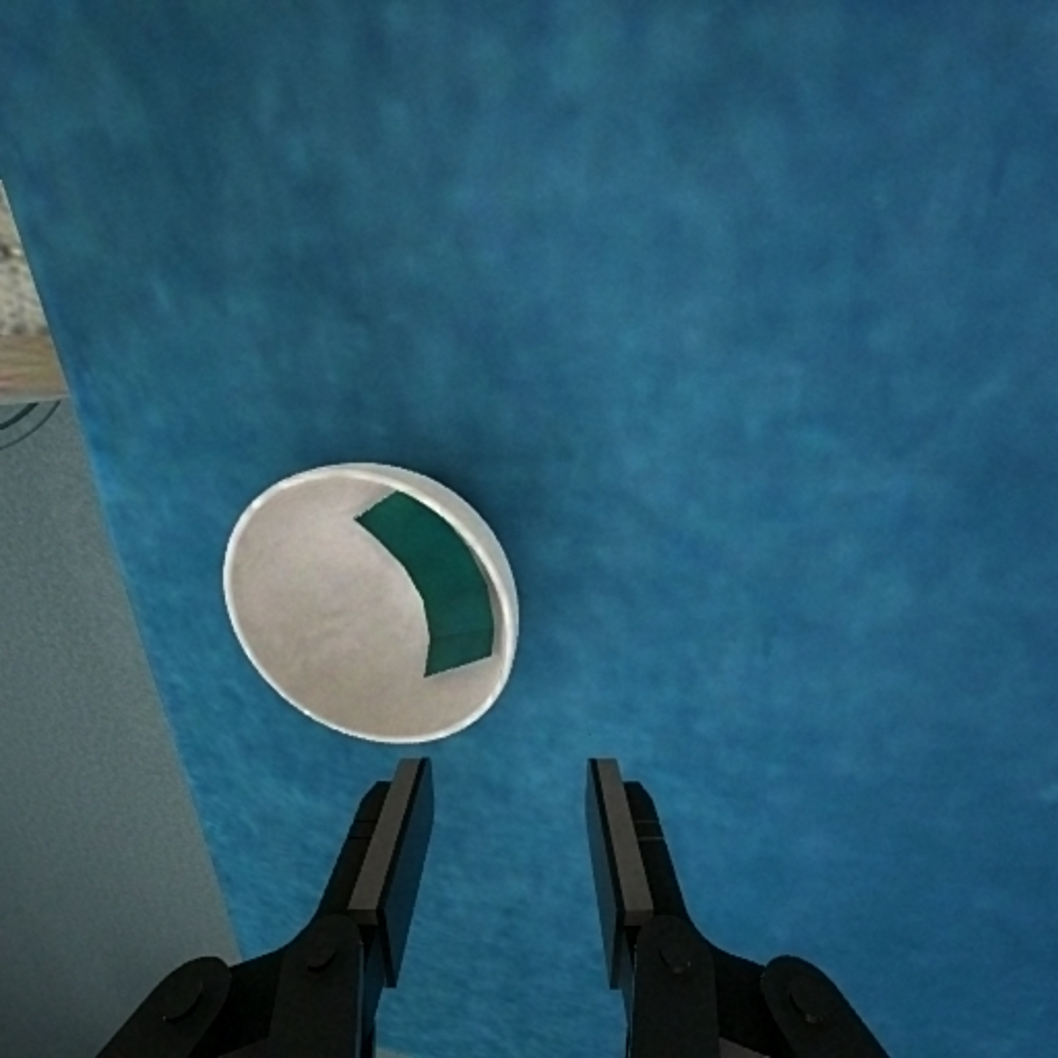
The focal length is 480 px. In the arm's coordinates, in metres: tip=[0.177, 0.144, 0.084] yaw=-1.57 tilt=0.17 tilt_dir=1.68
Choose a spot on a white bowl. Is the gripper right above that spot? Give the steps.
White bowl: pixel (335, 579)
Going straight down, the gripper lands at: (561, 582)
Offset right in the picture ≈ -0.107 m
Offset up in the picture ≈ 0.001 m
Picture right, in the arm's axes = (cos(yaw), sin(yaw)) = (cos(-1.57), sin(-1.57)) = (0.001, -1.000)
Picture up, in the arm's axes = (-sin(yaw), cos(yaw)) = (1.000, 0.001)
Move = offset right × picture right + offset up × picture up = -0.107 × (0.001, -1.000) + 0.001 × (1.000, 0.001) = (0.001, 0.107) m
New position = tip + move = (0.177, 0.144) + (0.001, 0.107) = (0.178, 0.251) m
Length of the move = √(0.001² + 0.107²) = 0.107 m
Lined up (within 0.02 m)? 0.107 ≥ 0.02, so no
